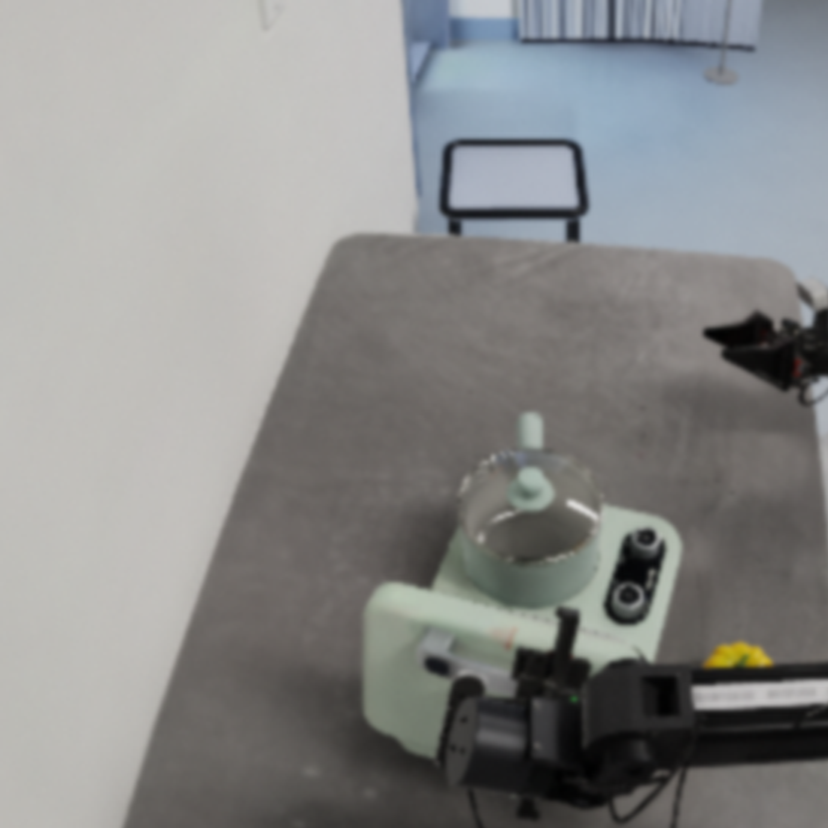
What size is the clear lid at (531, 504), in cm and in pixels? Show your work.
True size: about 15.6 cm
Opposite edges: (458, 504), (603, 504)
Apparent size = 603 - 458 = 145 px
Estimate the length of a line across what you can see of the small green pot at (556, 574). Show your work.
True size: about 14.2 cm
Opposite edges: (467, 570), (596, 559)
Apparent size = sqrt((596 - 467)^2 + (570 - 559)^2) = 129 px
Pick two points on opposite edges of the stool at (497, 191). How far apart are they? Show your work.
True size: about 34.2 cm
Opposite edges: (440, 191), (587, 191)
Apparent size = 587 - 440 = 147 px
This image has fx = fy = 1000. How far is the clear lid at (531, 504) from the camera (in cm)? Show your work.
Distance from the camera = focal length * true size / apparent size = 1000 * 15.6 / 145 = 107.6 cm
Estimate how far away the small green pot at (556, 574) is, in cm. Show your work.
Distance from the camera = focal length * true size / apparent size = 1000 * 14.2 / 129 = 110.1 cm
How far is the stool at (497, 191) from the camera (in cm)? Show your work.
Distance from the camera = focal length * true size / apparent size = 1000 * 34.2 / 147 = 232.7 cm
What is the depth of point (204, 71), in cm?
104.3
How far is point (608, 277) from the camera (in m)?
1.571
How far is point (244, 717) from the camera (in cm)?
107.4
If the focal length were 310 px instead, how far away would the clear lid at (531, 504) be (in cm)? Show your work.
Distance from the camera = focal length * true size / apparent size = 310 * 15.6 / 145 = 33.4 cm
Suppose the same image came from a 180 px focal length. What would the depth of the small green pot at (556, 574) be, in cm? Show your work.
Distance from the camera = focal length * true size / apparent size = 180 * 14.2 / 129 = 19.8 cm
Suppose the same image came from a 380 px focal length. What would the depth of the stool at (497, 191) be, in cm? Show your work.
Distance from the camera = focal length * true size / apparent size = 380 * 34.2 / 147 = 88.4 cm
